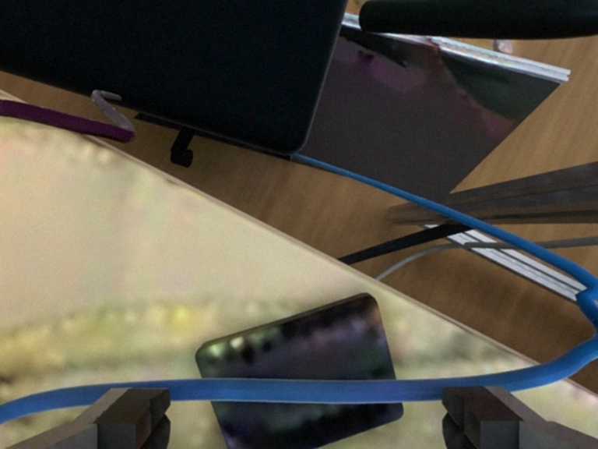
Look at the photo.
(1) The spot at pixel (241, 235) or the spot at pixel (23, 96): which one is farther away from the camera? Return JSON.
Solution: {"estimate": "spot at pixel (23, 96)"}
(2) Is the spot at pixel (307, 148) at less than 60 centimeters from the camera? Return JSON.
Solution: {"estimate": false}
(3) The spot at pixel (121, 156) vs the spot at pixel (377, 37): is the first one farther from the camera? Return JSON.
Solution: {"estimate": false}
